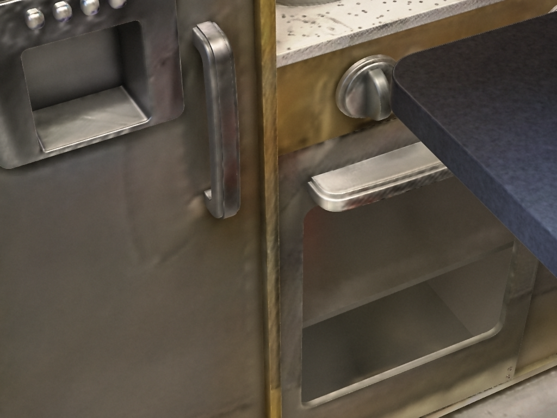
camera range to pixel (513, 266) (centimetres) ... 109
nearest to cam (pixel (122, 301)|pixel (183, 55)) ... pixel (183, 55)
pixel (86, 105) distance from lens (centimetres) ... 76
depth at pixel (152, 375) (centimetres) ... 93
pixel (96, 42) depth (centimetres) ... 75
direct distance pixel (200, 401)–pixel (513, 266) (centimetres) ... 35
